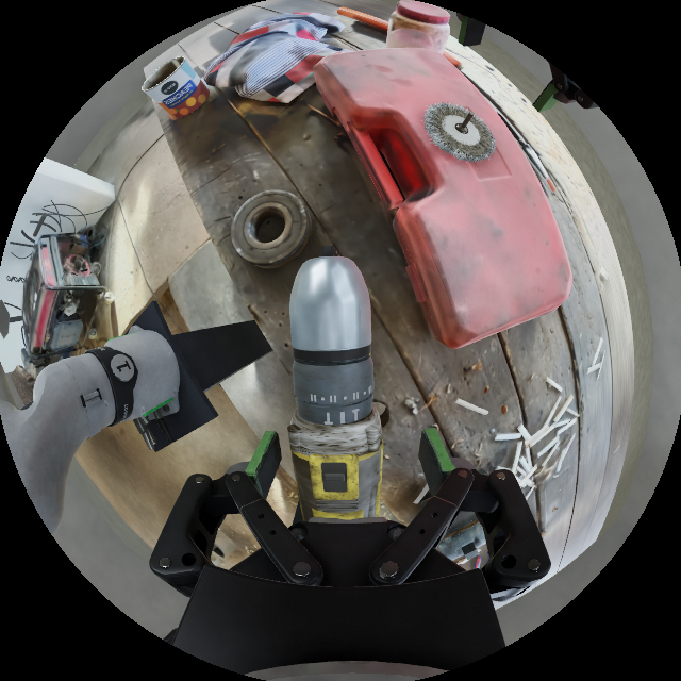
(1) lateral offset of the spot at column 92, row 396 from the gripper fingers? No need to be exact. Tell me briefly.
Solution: Maybe 31 cm to the left.
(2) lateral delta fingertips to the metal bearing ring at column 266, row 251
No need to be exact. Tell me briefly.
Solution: Something like 11 cm to the left.
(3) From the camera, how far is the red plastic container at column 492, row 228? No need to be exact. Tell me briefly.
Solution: Roughly 21 cm.
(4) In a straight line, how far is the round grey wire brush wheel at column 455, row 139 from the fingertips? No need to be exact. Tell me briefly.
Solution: Close to 32 cm.
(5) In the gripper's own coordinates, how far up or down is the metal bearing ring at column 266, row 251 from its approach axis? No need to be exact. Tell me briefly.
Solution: Move 14 cm up.
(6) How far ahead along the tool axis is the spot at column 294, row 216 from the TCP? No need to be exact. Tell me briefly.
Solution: About 18 cm along the axis.
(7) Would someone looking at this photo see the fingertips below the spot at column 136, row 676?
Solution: No.
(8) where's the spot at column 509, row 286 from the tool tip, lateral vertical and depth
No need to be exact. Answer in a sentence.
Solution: Shift 18 cm to the right, 10 cm up and 11 cm forward.
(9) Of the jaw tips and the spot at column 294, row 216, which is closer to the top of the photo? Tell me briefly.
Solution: The spot at column 294, row 216 is closer to the top edge than the jaw tips.
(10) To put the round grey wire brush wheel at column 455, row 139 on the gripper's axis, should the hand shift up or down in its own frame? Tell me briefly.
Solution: Move the gripper up.
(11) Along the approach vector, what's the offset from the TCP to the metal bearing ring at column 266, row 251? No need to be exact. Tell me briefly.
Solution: The metal bearing ring at column 266, row 251: 18 cm.
